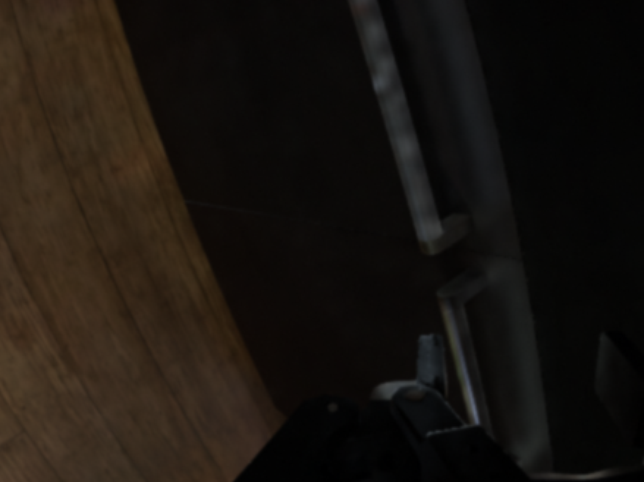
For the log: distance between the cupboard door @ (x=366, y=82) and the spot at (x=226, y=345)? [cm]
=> 74.1 centimetres
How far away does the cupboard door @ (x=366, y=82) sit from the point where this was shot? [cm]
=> 31.7 centimetres
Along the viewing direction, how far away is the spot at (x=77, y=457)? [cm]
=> 82.8 centimetres
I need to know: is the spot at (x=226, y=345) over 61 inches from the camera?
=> No
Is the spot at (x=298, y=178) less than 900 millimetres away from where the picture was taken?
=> Yes
